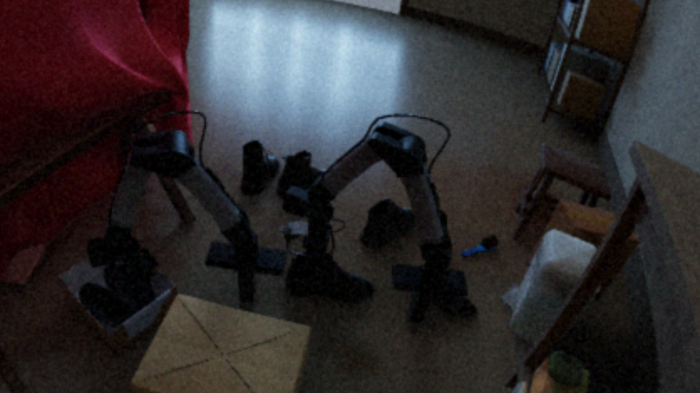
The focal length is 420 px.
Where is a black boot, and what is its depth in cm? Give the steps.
Location: (255, 179)
Opposite edges: (258, 193), (262, 146)
Apparent size = sqrt((262 - 258)^2 + (193 - 146)^2) = 47 px
Physical size: about 18.1 cm
Depth = focal length * physical size / apparent size = 420 * 18.1 / 47 = 161.7 cm
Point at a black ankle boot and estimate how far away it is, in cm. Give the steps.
Location: (300, 280)
Opposite edges: (286, 272), (369, 282)
Apparent size = sqrt((369 - 286)^2 + (282 - 272)^2) = 84 px
Physical size: about 25.8 cm
Depth = focal length * physical size / apparent size = 420 * 25.8 / 84 = 129.0 cm
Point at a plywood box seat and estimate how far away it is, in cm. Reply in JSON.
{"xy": [210, 365], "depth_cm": 83.1}
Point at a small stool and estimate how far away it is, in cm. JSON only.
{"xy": [560, 164], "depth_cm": 132.7}
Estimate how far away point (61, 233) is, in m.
1.368
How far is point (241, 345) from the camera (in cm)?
87.5
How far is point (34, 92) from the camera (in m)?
0.828
